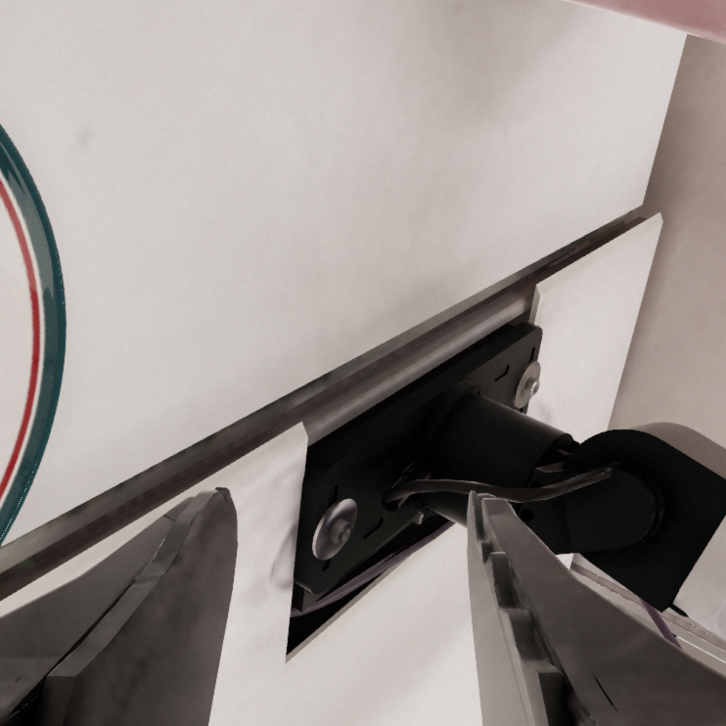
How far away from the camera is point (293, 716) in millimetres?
486

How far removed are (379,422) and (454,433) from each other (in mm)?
40

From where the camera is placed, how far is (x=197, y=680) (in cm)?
12.4

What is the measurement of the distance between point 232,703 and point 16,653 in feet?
1.187

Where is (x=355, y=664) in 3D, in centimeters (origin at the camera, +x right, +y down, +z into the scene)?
(-0.4, 16.4, 52.7)

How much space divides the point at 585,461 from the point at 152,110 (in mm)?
240

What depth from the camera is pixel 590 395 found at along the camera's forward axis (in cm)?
69.5

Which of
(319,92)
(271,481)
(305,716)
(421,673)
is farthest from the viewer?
(421,673)

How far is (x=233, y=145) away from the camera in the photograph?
29.5 centimetres

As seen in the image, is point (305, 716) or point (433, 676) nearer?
point (305, 716)

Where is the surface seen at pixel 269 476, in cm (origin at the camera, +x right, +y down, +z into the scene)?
(-3.7, 4.5, 38.0)

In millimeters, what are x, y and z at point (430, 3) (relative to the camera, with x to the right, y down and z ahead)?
(25, -132, 349)

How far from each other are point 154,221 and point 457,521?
9.41 inches

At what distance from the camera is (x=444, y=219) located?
42.2cm

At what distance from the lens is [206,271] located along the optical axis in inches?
12.14

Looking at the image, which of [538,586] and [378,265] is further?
[378,265]

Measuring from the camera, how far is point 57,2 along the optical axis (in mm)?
228

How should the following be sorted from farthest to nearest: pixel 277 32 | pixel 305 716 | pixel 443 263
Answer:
pixel 305 716
pixel 443 263
pixel 277 32

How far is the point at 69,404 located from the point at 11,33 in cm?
10.7

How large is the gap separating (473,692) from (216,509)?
659 mm

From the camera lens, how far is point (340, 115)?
332mm

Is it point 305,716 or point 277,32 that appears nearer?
point 277,32

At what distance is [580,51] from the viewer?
468 mm
